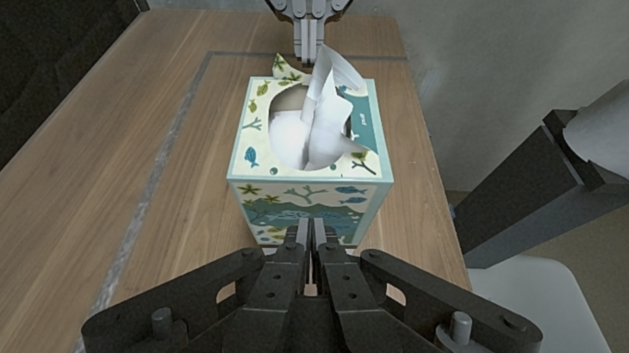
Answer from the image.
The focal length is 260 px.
<question>Relative to the gripper, where exactly is the white tissue near <320, 106>: left/right, above/below, ahead/behind in centimeters? Reply in plain English.</question>
<answer>0.6cm right, 7.5cm up and 0.9cm forward from the fingertips.</answer>
<question>Tell me the distance from the viewpoint to the surface at <329, 131>. Report lengths in centimeters. Reply in plain English.</question>
<answer>That's 15.6cm.</answer>
<question>How should I move, left or right, to get my gripper in line with the surface at <329, 131>? Reply in plain English.</question>
<answer>Easy: right.</answer>
